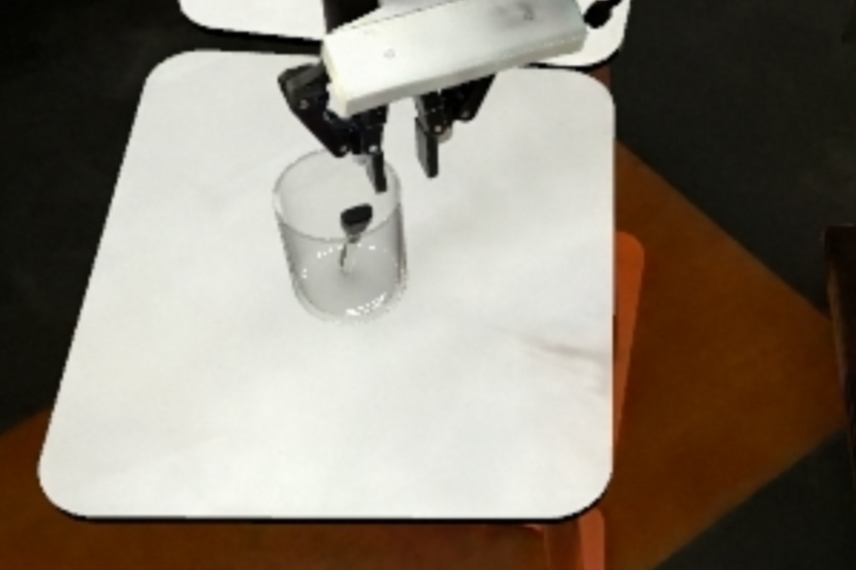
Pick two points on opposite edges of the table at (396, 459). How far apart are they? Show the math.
True size ≈ 35.8 cm
Endpoints: (40, 456), (612, 461)
Size in pixels = √((612 - 40)² + (461 - 456)²) = 572 px
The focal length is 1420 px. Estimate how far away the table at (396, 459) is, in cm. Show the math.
Depth = focal length · true size / size in pixels = 1420 · 35.8 / 572 = 88.9 cm
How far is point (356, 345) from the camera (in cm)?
94.4
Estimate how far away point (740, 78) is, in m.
2.012
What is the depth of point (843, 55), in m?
2.042
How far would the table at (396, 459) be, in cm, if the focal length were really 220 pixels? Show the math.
Depth = focal length · true size / size in pixels = 220 · 35.8 / 572 = 13.8 cm
